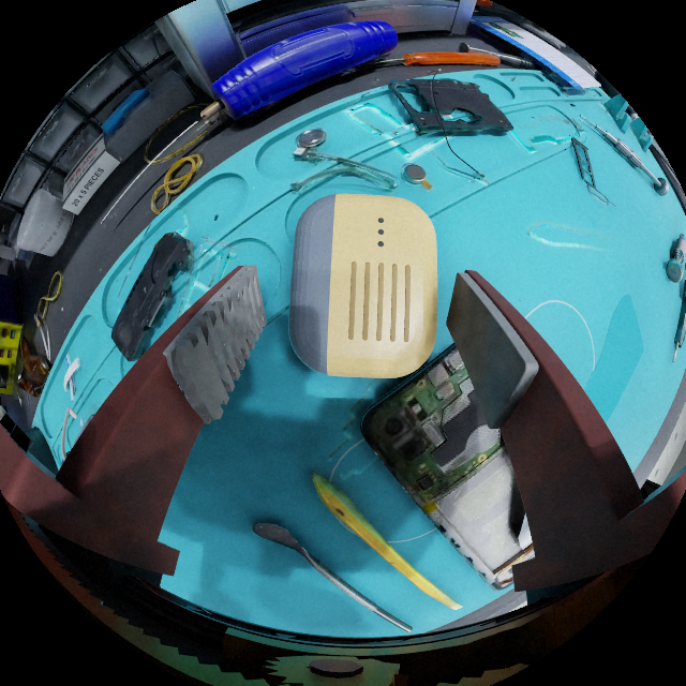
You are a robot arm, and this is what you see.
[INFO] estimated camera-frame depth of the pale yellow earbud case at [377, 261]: 0.072 meters
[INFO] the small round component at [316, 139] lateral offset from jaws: Left: 0.020 meters
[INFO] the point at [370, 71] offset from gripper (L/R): Right: 0.007 meters
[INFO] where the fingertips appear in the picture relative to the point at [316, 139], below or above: Below
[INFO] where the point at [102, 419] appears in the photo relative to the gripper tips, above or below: Below
